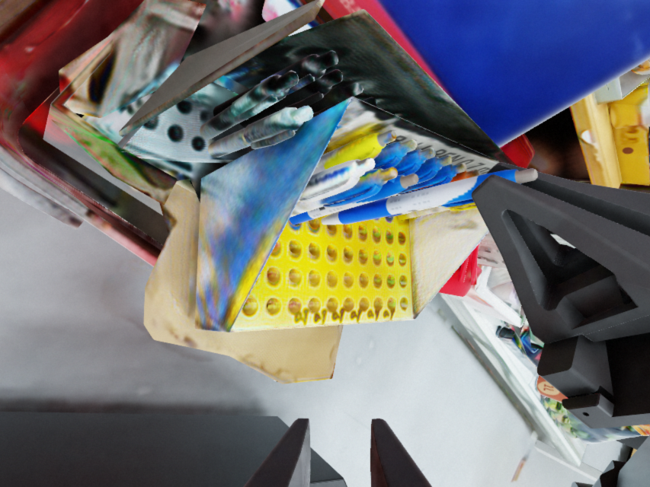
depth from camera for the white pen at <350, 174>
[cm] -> approximately 16.9 centimeters
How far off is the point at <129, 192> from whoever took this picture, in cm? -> approximately 38.1 centimeters
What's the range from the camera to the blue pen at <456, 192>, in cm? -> approximately 17.8 centimeters
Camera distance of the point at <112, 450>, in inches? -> approximately 19.6 inches
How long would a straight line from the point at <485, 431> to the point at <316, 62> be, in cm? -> approximately 152.4 centimeters
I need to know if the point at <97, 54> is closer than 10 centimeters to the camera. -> no
